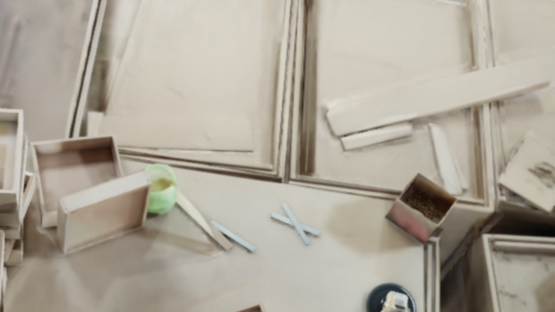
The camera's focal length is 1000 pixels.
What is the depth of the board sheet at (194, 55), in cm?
263.4
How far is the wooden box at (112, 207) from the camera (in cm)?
219.2
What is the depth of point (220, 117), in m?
2.557
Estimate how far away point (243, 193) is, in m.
2.431
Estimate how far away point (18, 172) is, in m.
2.023
